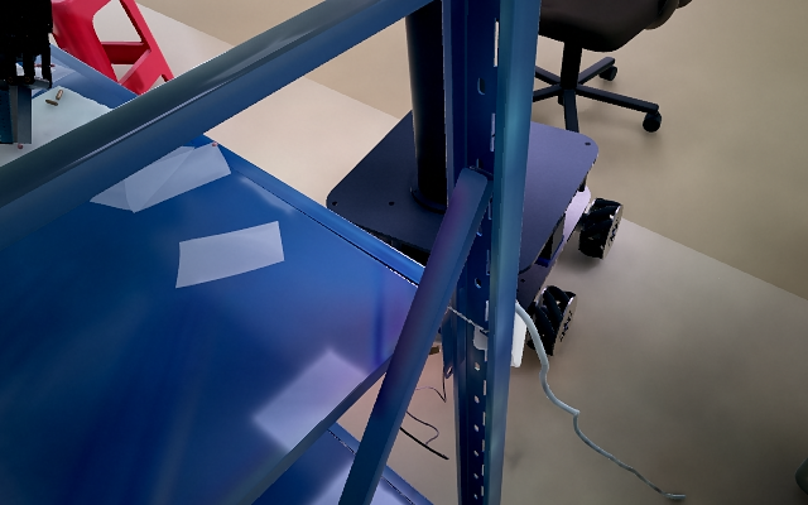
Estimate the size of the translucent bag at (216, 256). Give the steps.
True span ≈ 9.6 cm
Edges: (179, 264), (281, 243)
Apparent span = sqrt((281 - 179)^2 + (264 - 243)^2) = 104 px
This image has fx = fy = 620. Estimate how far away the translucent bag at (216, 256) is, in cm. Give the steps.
Depth = focal length * true span / apparent span = 620 * 9.6 / 104 = 57.2 cm
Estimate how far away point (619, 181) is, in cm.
173.4
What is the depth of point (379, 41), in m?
2.431
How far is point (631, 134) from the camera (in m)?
1.882
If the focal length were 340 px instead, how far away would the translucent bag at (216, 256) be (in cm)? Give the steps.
Depth = focal length * true span / apparent span = 340 * 9.6 / 104 = 31.4 cm
